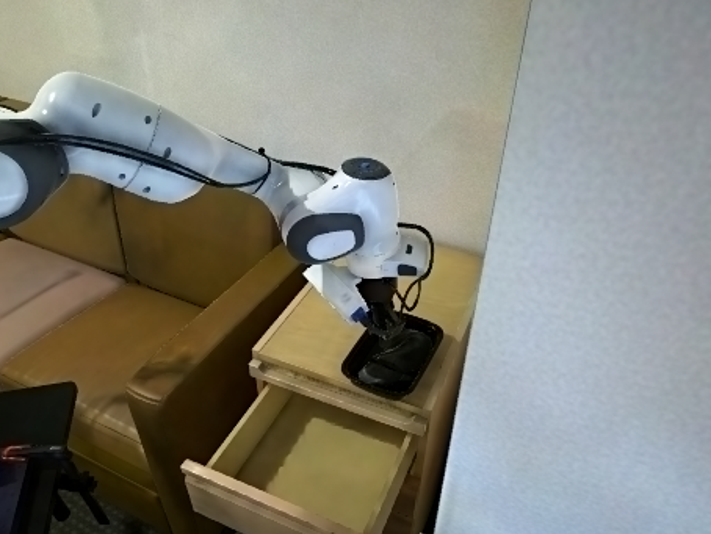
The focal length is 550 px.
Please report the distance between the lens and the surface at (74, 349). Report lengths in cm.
About 155 cm
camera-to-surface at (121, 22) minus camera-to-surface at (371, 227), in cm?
About 77 cm
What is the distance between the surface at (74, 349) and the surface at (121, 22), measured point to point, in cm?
About 92 cm
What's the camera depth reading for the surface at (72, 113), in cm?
About 58 cm
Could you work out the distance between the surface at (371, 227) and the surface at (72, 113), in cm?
About 40 cm
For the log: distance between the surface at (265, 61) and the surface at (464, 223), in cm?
About 65 cm
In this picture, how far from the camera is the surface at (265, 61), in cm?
About 142 cm
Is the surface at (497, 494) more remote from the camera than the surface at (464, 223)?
No
